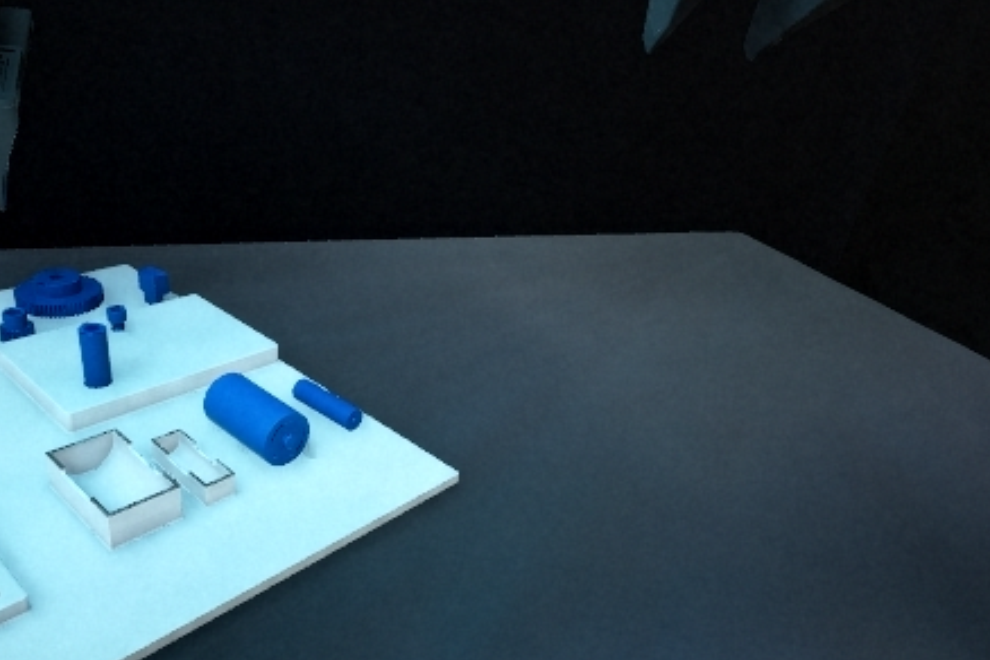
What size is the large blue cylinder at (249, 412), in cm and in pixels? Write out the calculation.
True size ~ 6.6 cm
Opposite edges: (210, 384), (302, 451)
Apparent size = sqrt((302 - 210)**2 + (451 - 384)**2) = 114 px
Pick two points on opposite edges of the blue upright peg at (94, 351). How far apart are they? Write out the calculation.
True size ~ 3.9 cm
Opposite edges: (91, 323), (100, 388)
Apparent size = sqrt((100 - 91)**2 + (388 - 323)**2) = 66 px
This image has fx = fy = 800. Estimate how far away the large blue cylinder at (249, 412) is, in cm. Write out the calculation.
Distance from the camera = focal length * true size / apparent size = 800 * 6.6 / 114 = 46.3 cm
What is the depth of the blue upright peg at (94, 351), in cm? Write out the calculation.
Distance from the camera = focal length * true size / apparent size = 800 * 3.9 / 66 = 47.3 cm
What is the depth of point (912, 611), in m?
0.399
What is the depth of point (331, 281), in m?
0.704
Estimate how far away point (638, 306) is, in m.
0.713
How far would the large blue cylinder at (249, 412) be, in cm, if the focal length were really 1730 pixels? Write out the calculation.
Distance from the camera = focal length * true size / apparent size = 1730 * 6.6 / 114 = 100.2 cm
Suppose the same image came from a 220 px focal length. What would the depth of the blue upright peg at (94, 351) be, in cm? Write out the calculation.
Distance from the camera = focal length * true size / apparent size = 220 * 3.9 / 66 = 13.0 cm
